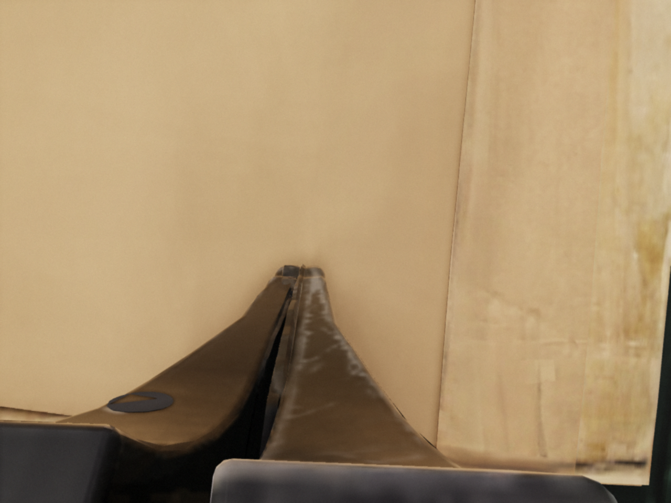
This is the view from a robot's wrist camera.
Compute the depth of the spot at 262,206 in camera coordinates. around 16.5 centimetres
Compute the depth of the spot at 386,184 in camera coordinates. around 16.2 centimetres
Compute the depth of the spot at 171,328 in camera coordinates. around 16.6 centimetres
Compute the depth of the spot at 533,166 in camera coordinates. around 16.2 centimetres
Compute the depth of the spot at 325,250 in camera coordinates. around 16.3 centimetres
